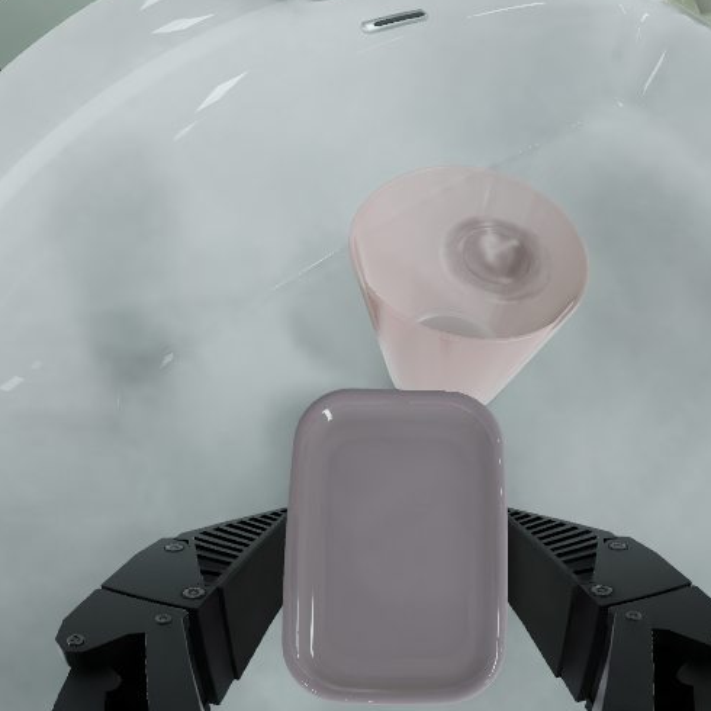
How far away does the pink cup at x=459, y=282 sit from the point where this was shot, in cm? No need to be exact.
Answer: About 19 centimeters.
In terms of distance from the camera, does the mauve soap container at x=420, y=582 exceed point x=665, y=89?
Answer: No.
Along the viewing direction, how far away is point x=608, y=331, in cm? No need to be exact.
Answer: About 19 centimeters.
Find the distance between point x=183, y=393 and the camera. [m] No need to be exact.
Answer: About 0.21 meters.
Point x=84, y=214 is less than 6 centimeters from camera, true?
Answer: No.
